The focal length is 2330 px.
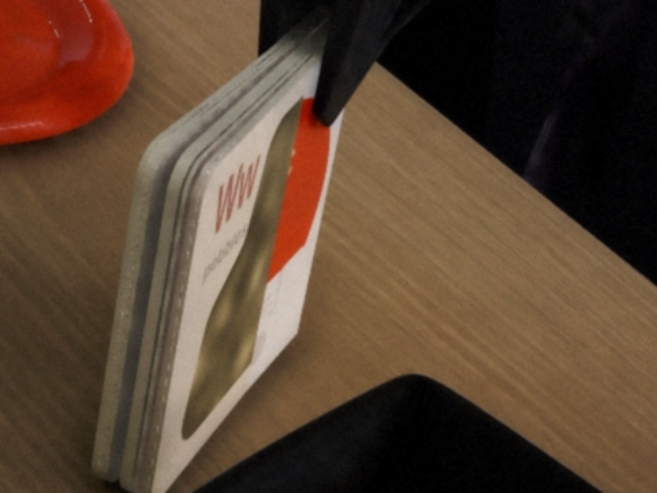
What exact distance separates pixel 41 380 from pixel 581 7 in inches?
14.79

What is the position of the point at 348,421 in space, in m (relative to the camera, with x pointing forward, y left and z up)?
(0.515, -0.005, -0.039)

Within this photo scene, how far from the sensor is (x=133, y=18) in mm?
780

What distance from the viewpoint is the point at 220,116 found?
544 millimetres

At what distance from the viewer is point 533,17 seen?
2.48 metres

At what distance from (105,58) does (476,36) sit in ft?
1.40

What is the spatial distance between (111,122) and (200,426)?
162mm

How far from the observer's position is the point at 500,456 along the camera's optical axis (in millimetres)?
522

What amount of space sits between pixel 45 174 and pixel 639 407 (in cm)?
18.6

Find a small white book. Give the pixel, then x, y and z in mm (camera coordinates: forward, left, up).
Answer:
(180,307), at (536, 34, -14)

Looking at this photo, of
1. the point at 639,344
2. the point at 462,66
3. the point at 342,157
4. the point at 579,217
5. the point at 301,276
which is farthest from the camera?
the point at 579,217

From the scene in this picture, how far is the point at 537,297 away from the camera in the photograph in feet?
2.29

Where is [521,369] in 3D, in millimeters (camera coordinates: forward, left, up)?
(663, -55, -35)

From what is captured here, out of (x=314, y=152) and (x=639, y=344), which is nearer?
(x=314, y=152)

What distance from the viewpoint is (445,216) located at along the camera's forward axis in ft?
2.37

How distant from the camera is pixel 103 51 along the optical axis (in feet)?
2.41

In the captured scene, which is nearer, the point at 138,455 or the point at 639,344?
the point at 138,455

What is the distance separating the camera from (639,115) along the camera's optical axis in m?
2.35
